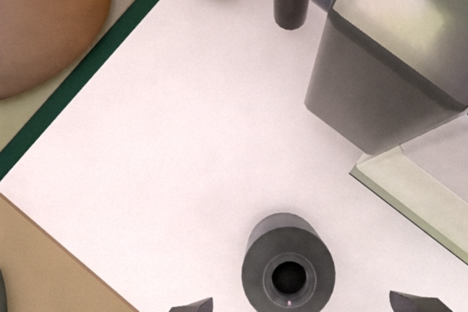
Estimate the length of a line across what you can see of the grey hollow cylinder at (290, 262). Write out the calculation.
Physical size ≈ 5.1 cm
Edges: (243, 262), (333, 262)
Apparent size = 333 - 243 = 90 px
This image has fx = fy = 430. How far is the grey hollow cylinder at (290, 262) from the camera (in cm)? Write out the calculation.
Depth = focal length * physical size / apparent size = 430 * 5.1 / 90 = 24.4 cm
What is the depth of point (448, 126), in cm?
17.6
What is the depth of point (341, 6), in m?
0.163
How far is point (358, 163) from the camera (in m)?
0.366
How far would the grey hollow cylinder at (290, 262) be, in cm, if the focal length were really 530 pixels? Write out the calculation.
Depth = focal length * physical size / apparent size = 530 * 5.1 / 90 = 30.0 cm
